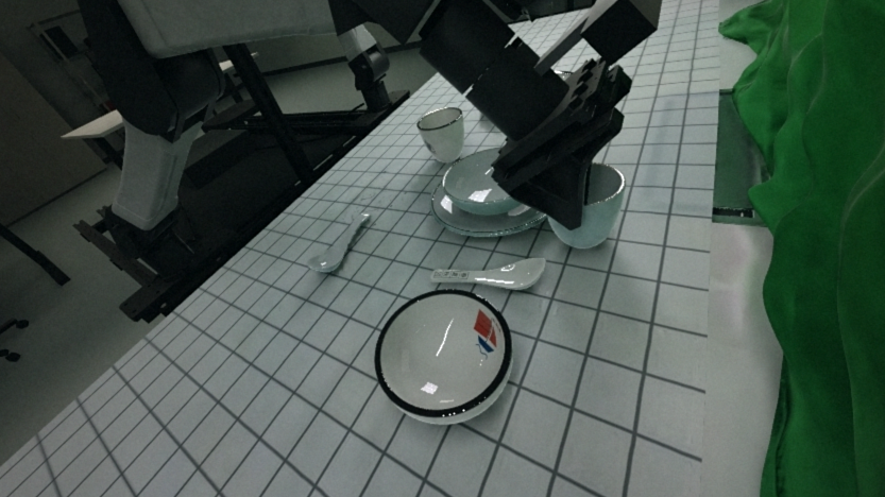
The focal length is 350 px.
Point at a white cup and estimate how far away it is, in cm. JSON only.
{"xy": [444, 140], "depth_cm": 56.2}
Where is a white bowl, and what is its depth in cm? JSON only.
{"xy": [445, 333], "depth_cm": 33.4}
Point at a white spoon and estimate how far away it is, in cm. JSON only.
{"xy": [523, 272], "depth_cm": 37.2}
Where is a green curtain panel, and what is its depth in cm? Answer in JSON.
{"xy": [815, 49], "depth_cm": 35.0}
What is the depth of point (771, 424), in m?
0.23
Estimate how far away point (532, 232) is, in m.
0.42
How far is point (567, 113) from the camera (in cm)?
23.6
